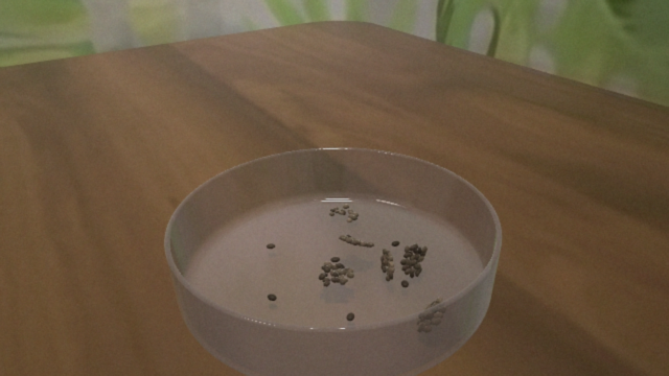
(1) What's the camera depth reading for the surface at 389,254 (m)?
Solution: 0.143 m
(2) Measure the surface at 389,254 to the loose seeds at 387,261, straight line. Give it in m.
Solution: 0.003 m
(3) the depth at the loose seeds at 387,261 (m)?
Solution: 0.146 m
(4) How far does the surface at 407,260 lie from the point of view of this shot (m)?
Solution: 0.145 m
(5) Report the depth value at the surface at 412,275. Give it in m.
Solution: 0.148 m
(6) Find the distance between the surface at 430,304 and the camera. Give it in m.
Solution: 0.133 m
